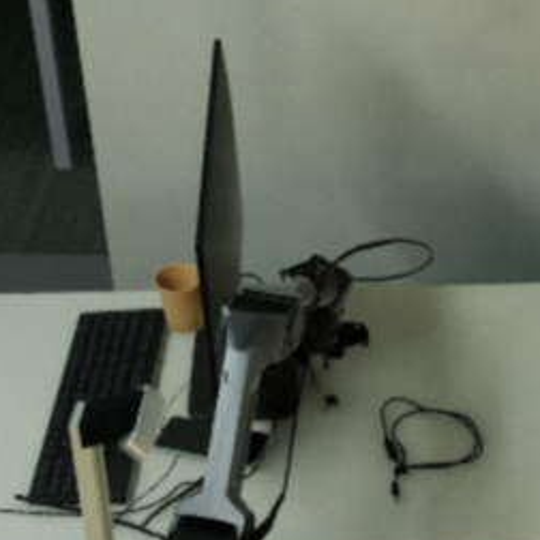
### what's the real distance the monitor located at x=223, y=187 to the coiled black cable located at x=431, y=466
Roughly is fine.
About 48 cm

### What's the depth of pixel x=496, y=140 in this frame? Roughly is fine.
About 353 cm

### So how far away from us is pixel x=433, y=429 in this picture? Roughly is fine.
About 289 cm

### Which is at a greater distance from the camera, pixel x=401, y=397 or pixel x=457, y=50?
Pixel x=457, y=50

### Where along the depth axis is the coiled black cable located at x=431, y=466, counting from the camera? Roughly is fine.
About 282 cm

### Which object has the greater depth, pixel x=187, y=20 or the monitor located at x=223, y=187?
Pixel x=187, y=20

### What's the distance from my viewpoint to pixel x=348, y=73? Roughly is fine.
About 350 cm

